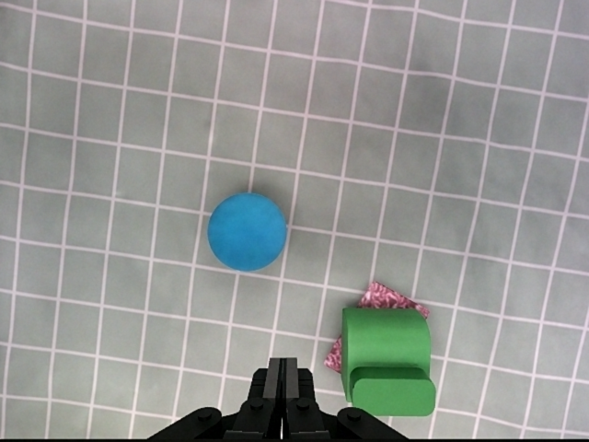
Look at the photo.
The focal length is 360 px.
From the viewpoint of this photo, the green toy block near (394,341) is 27.4cm away.
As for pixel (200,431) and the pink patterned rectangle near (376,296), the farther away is the pink patterned rectangle near (376,296).
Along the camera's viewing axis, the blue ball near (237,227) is 24.8cm out.
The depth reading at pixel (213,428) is 12.3cm.
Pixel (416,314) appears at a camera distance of 29.2cm.
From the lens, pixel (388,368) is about 27.2cm away.
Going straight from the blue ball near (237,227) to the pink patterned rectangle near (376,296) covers 13.9cm.
